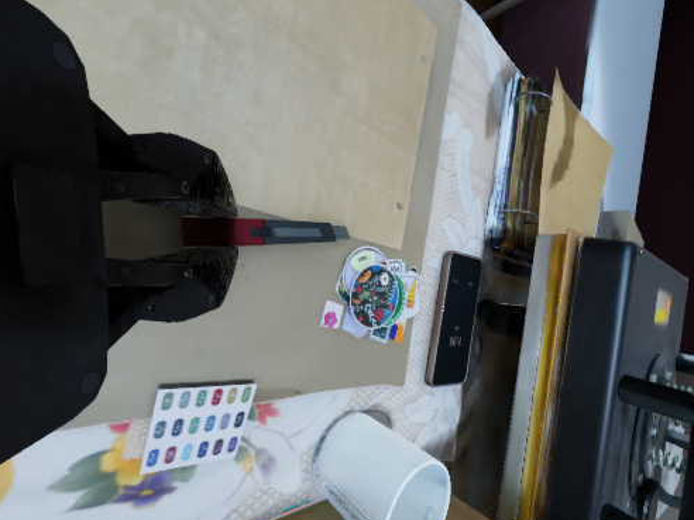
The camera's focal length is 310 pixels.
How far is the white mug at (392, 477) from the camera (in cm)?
23.5
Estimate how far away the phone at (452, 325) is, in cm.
36.3
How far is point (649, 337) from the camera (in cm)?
34.7
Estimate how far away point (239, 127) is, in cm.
21.2
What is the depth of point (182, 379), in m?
0.20
